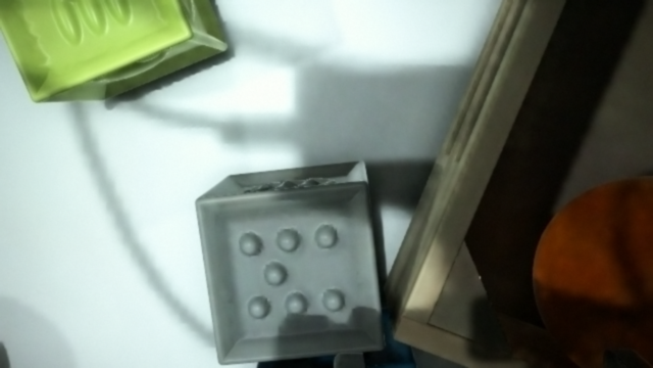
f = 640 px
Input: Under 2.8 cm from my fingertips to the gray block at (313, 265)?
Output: no
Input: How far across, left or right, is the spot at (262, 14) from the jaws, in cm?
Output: 6.4 cm to the left
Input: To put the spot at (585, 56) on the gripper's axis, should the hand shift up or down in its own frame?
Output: up
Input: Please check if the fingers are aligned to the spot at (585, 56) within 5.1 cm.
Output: no
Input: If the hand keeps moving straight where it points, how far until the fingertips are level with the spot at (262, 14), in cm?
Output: ~9.2 cm
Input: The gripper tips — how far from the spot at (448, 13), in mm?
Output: ~136 mm
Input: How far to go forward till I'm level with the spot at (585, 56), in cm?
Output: ~8.5 cm
